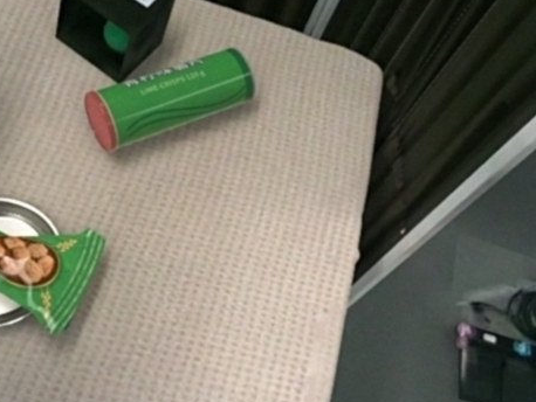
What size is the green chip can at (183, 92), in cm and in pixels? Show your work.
Actual span ≈ 18.2 cm
Opposite edges: (111, 118), (251, 68)
Apparent span = √((251 - 111)² + (118 - 68)²) = 149 px
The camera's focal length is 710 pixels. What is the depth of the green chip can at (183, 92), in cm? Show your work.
Distance = focal length × actual span / apparent span = 710 × 18.2 / 149 = 86.7 cm
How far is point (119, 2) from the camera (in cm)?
83.5
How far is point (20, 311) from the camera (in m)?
0.715
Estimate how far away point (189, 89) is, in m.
0.820
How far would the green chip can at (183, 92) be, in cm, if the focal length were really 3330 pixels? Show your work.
Distance = focal length × actual span / apparent span = 3330 × 18.2 / 149 = 406.8 cm
